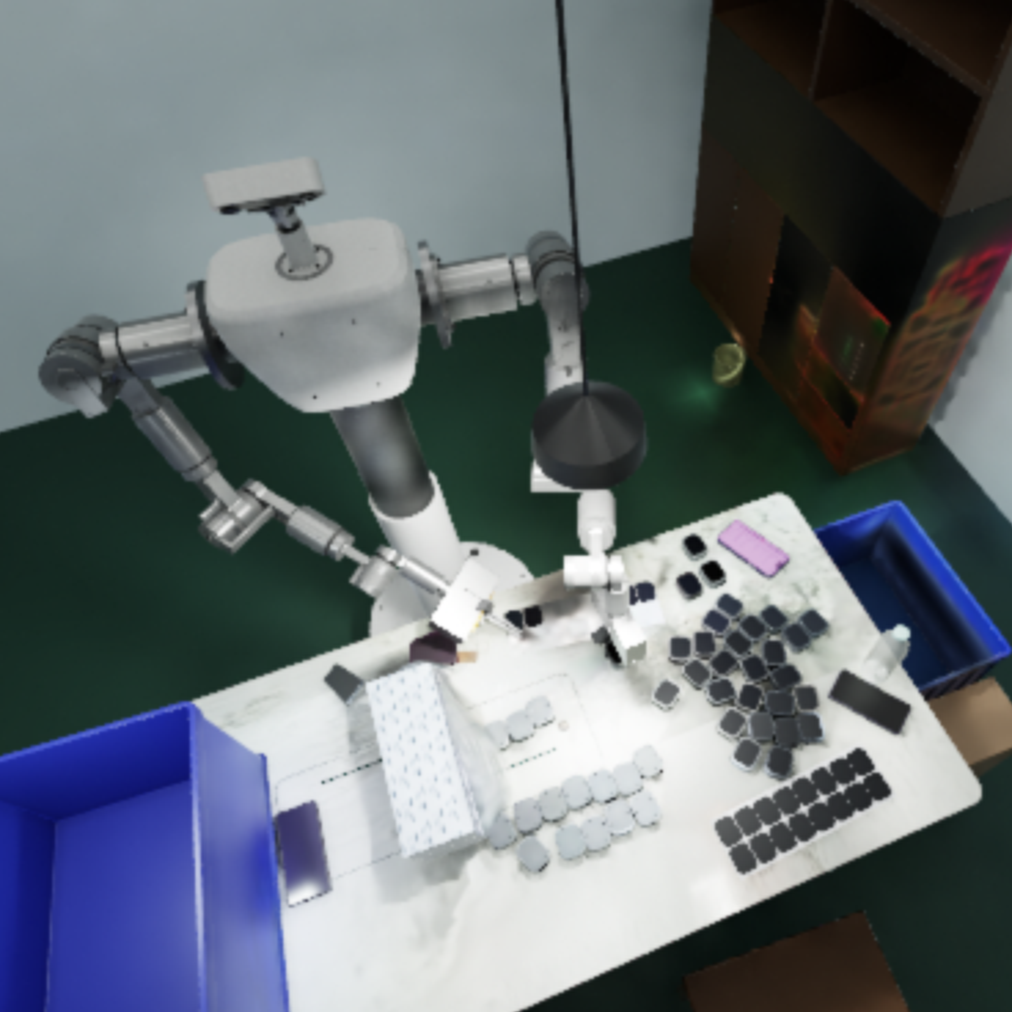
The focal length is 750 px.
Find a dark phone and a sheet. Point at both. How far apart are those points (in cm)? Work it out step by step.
Dark phone: pixel (298, 870), depth ≈ 140.3 cm
Sheet: pixel (785, 820), depth ≈ 142.8 cm
Gap across the image ≈ 92.6 cm
Depth gap = 142.8 - 140.3 = 2.5 cm
Distance = sqrt(gap across the image^2 + depth gap^2) = sqrt(92.6^2 + 2.5^2) = 92.6 cm
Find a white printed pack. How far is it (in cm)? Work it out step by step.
Pixel: (457, 752)
Edge pixels: (423, 660), (463, 846)
Size in pixels = sqrt((463 - 423)^2 + (846 - 660)^2) = 190 px
Actual size ≈ 37.2 cm
Depth = focal length * actual size / size in pixels = 750 * 37.2 / 190 = 146.8 cm
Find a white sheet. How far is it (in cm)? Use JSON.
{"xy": [567, 611], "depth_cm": 168.0}
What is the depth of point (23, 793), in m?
1.33
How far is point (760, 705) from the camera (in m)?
1.54
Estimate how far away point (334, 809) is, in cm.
147.2
